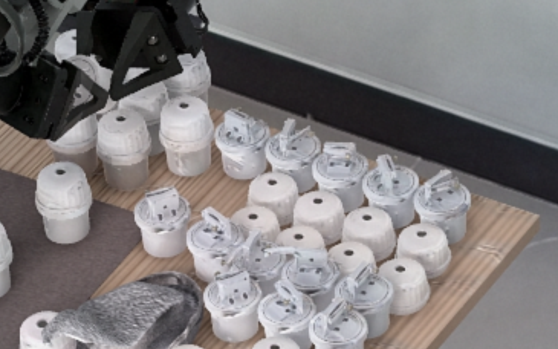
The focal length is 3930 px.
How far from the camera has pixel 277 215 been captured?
11.384 feet

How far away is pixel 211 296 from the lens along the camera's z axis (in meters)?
3.351

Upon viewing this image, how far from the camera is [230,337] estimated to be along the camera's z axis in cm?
335.6

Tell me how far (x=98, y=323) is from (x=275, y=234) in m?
0.201

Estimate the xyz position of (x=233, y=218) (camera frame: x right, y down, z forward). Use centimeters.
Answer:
(-4.0, 3.8, 344.5)

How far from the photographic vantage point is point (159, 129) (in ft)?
11.577

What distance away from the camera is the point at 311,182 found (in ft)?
11.524

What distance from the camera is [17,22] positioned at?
10.561ft

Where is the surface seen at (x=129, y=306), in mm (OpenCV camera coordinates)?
(-128, 113, 3346)

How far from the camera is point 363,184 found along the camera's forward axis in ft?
11.339

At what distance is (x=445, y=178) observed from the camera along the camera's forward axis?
135.02 inches

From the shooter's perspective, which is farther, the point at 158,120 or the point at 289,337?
the point at 158,120

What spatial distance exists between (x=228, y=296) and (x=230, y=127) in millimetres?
231

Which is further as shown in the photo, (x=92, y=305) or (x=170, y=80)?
(x=170, y=80)

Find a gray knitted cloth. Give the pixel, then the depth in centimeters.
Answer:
(116, 343), 330.6 centimeters

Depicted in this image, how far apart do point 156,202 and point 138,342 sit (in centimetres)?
16.1

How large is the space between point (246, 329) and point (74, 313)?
15.1 centimetres
